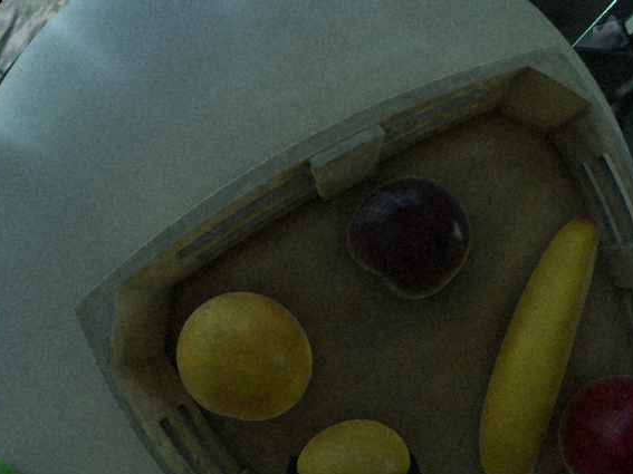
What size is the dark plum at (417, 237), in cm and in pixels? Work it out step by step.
True span ≈ 4.7 cm
Opposite edges: (366, 197), (458, 269)
Apparent span = √((458 - 366)² + (269 - 197)²) = 117 px
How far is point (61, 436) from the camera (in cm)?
15.7
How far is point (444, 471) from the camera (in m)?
0.150
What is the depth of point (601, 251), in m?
0.152
